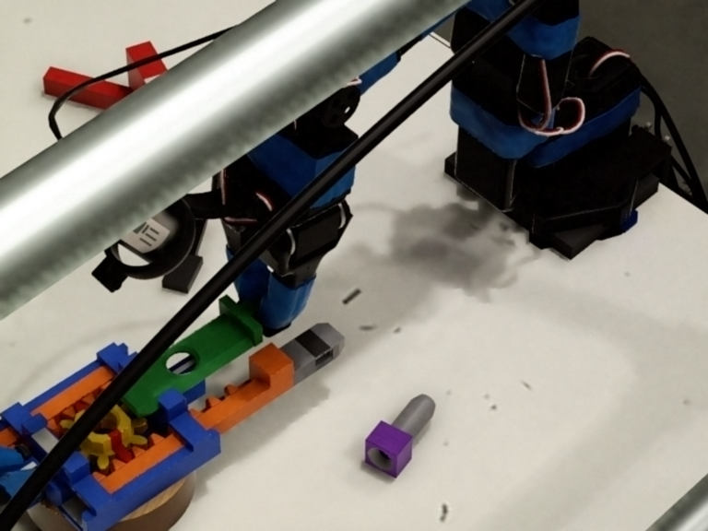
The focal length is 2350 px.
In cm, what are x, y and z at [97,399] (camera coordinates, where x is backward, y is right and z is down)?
(-50.6, -5.5, 2.9)

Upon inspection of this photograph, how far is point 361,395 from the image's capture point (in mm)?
1284

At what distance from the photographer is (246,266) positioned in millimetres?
516

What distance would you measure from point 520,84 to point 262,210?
0.588 feet

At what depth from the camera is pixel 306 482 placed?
124.4 centimetres

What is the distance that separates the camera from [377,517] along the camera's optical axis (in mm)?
1229

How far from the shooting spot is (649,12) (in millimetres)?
2602

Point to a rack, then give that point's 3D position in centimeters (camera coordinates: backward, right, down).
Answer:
(268,364), at (-123.1, -4.5, 5.2)

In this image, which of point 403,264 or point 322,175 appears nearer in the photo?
point 322,175

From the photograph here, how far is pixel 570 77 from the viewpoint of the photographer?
134.3 centimetres

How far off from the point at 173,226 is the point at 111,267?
3.8 centimetres

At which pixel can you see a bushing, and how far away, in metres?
(403, 430), 1.246 metres

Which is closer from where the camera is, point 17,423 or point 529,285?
point 17,423

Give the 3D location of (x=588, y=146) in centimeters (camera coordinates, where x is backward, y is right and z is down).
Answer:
(-136.8, 13.7, -7.0)

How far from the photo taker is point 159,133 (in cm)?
51.6

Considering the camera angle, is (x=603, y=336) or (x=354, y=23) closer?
(x=354, y=23)

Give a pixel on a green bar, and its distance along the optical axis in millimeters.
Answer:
[220, 343], 1231 millimeters

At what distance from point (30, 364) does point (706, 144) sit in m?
1.30

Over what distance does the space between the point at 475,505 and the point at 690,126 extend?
4.296 feet

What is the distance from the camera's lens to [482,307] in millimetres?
1328
